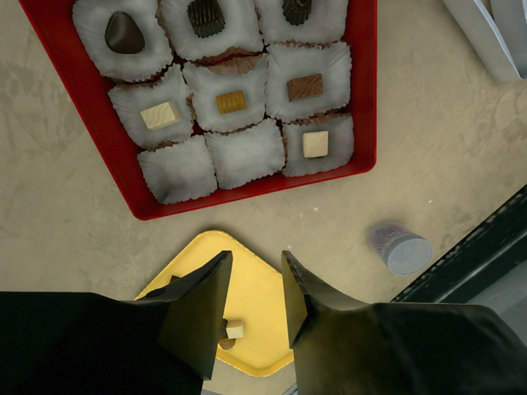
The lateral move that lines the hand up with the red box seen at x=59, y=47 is 6.3 inches left.
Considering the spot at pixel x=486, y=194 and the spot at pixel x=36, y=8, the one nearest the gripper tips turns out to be the spot at pixel x=36, y=8.
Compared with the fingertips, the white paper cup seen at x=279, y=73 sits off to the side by 0.9 inches right.
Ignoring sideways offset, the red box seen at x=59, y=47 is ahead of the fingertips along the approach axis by 4.3 inches.
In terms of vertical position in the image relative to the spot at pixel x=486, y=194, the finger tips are further down.
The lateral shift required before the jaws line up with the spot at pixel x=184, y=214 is 4.1 inches left.
